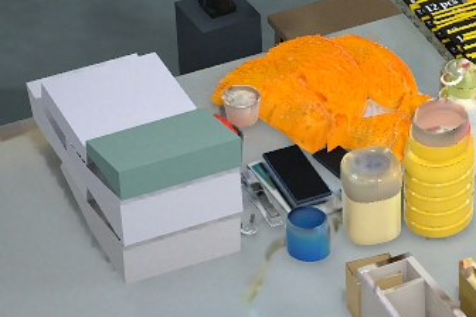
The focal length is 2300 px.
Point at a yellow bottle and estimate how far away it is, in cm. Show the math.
Pixel: (437, 173)
Opposite edges: (404, 180), (474, 180)
Size in the image = 474 - 404 = 70 px
True size ≈ 13.5 cm
Depth = focal length × true size / size in the image = 2300 × 13.5 / 70 = 443.6 cm
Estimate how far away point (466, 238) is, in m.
4.404
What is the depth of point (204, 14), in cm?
500.8
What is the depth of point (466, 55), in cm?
475.4
